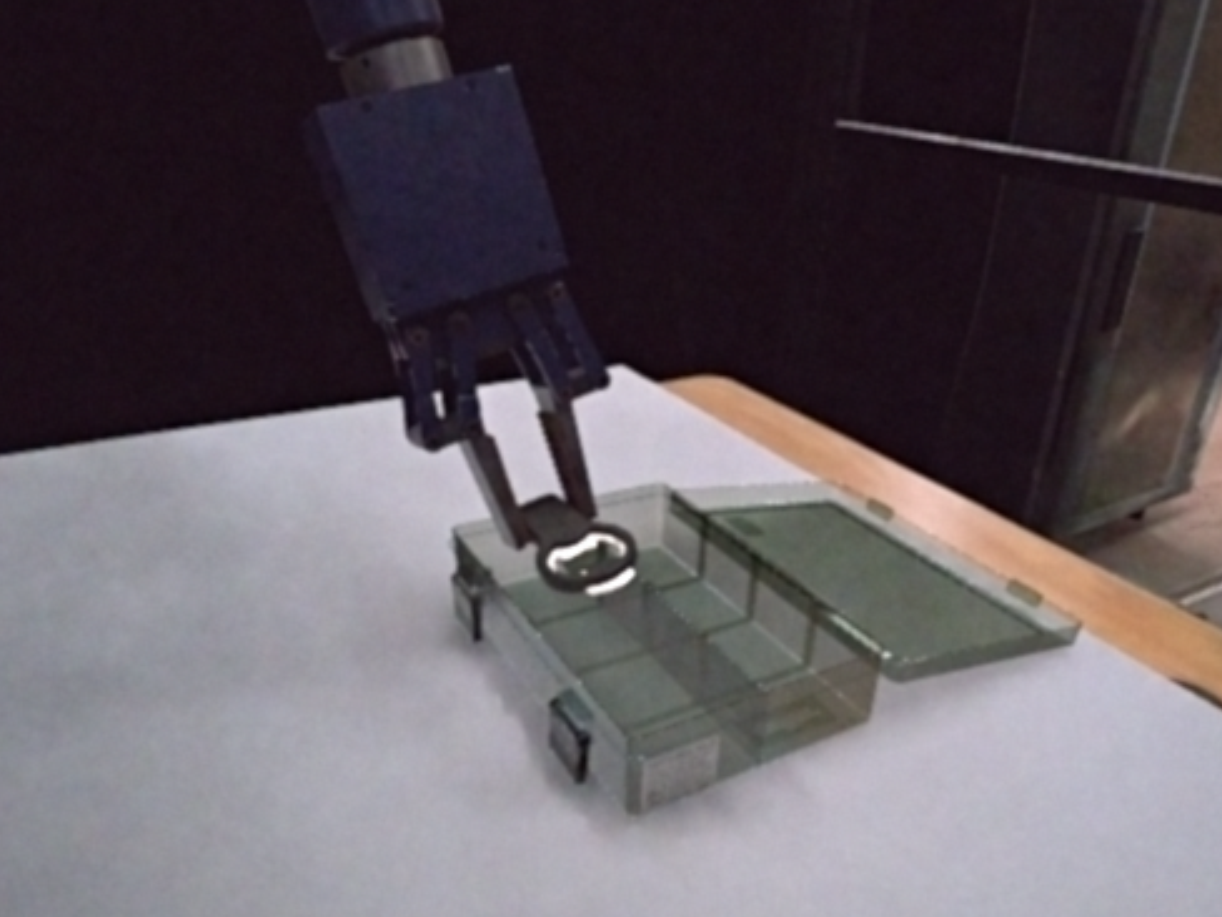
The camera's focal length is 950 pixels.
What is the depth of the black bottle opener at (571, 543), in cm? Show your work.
True size ≈ 4.2 cm
Edges: (536, 554), (625, 529)
Apparent size = sqrt((625 - 536)^2 + (554 - 529)^2) = 92 px
Distance = focal length * true size / apparent size = 950 * 4.2 / 92 = 43.4 cm
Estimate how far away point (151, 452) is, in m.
0.658
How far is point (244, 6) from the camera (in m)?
1.263
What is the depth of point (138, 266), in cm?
133.2
